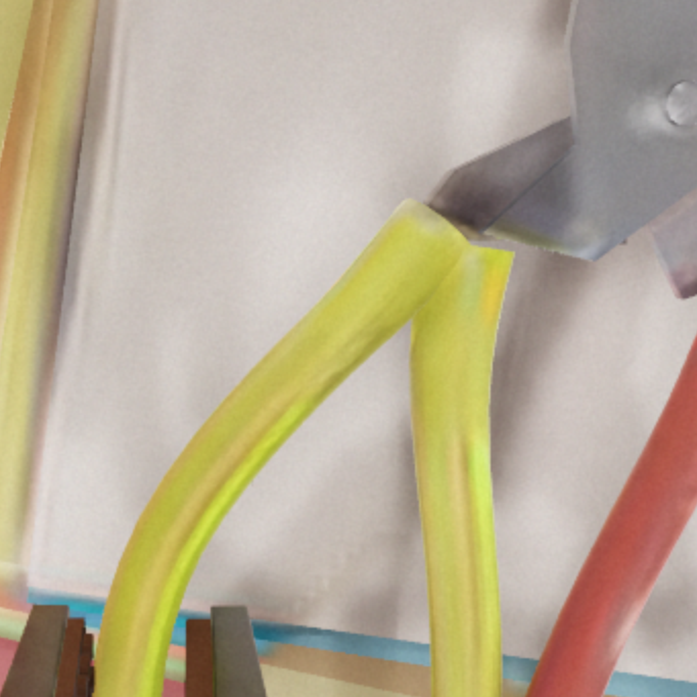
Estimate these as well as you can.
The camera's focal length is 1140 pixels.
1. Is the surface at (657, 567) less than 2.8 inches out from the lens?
No.
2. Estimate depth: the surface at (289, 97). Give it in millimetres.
Somewhere near 163 millimetres.
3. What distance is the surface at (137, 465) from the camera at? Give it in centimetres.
Roughly 17.0 centimetres from the viewpoint.
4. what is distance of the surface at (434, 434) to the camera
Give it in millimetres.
I'd estimate 139 millimetres.
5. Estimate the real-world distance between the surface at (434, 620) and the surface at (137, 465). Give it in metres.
Close to 0.052 metres.
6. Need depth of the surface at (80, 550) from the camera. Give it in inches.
Roughly 6.7 inches from the viewpoint.
